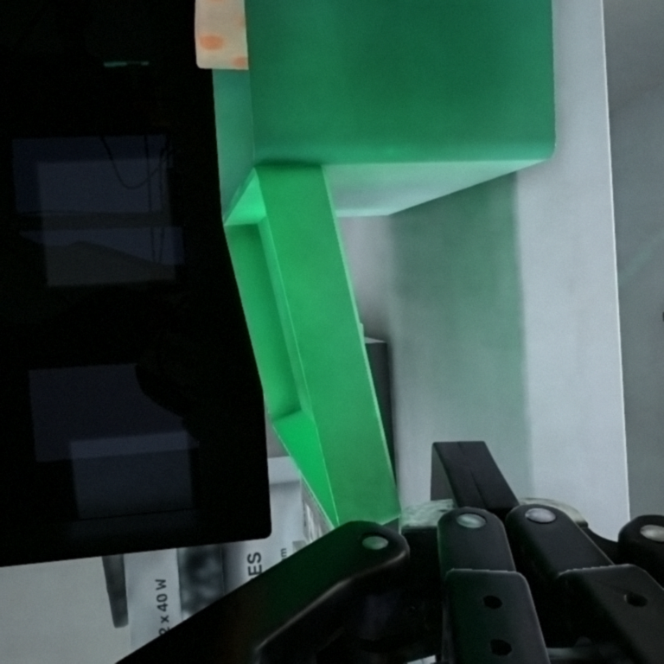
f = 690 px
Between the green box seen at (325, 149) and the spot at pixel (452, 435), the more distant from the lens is the spot at pixel (452, 435).
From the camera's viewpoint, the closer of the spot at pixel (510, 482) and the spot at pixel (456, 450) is the spot at pixel (456, 450).
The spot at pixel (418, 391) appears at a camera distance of 271 millimeters.
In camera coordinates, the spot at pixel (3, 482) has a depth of 399 millimeters.
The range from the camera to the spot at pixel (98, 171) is 405 millimeters.
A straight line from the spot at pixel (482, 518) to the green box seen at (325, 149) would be 80 millimeters long.
